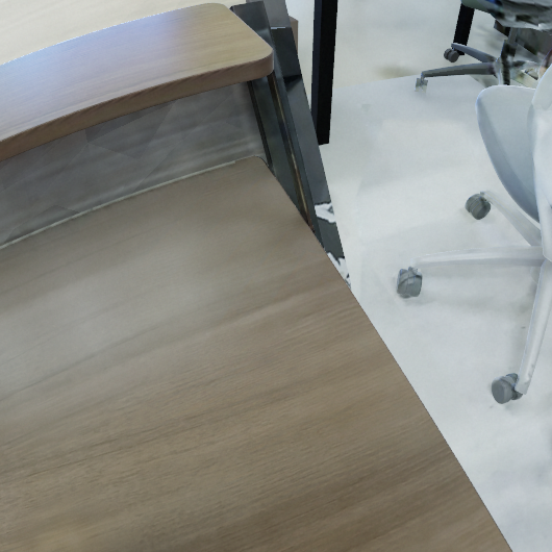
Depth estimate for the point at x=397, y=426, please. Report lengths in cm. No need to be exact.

~31 centimeters

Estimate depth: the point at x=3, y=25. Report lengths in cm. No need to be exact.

~40 centimeters

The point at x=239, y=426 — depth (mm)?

~314 millimeters

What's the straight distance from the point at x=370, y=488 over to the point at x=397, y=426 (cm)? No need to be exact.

~5 centimeters

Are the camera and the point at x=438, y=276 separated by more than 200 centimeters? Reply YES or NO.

NO

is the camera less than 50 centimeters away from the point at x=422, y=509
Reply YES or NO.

YES

